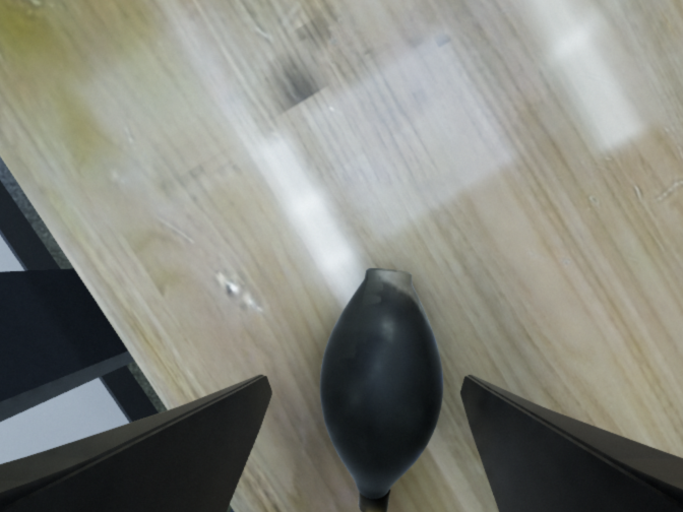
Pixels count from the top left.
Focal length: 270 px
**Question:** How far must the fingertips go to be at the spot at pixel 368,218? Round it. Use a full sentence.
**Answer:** The distance from the fingertips to the spot at pixel 368,218 is 3 inches.

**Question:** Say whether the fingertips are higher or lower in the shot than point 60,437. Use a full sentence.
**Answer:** In the shot, the fingertips appear higher than point 60,437.

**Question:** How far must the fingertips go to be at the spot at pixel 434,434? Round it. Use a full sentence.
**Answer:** The distance from the fingertips to the spot at pixel 434,434 is 3 inches.

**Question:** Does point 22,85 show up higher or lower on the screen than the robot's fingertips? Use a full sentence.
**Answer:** Point 22,85 is higher in the frame.

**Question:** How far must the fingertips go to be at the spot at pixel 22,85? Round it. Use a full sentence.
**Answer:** The distance from the fingertips to the spot at pixel 22,85 is 9 inches.

